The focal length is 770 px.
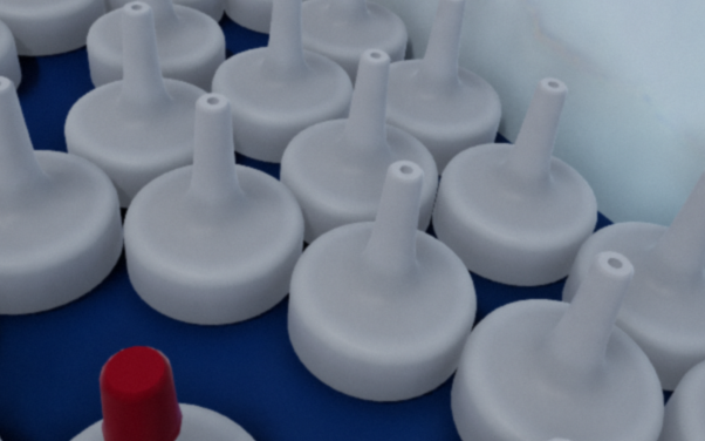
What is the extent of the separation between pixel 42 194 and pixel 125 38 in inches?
1.30

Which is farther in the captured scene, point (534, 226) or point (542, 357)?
point (534, 226)

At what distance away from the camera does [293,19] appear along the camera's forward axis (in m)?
0.16

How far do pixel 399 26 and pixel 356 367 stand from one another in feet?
0.34

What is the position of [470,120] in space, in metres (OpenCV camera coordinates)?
(0.026, -0.022, 0.168)

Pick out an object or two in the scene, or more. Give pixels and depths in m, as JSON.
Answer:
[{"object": "white nozzle", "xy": [535, 239], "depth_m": 0.143}]

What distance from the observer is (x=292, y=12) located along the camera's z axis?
15.9 centimetres

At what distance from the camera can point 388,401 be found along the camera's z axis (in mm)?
128

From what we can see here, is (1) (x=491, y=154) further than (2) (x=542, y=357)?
Yes

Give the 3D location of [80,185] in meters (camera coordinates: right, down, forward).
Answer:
(-0.049, -0.006, 0.140)

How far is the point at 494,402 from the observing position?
0.12m

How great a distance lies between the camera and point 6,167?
0.417 ft

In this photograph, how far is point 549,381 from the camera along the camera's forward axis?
116 mm

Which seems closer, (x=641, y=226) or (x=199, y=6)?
(x=641, y=226)

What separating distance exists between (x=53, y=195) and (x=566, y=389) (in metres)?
0.09

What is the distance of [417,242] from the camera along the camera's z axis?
5.45 inches

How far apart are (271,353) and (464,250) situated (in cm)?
4.3

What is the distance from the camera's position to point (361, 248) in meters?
0.14
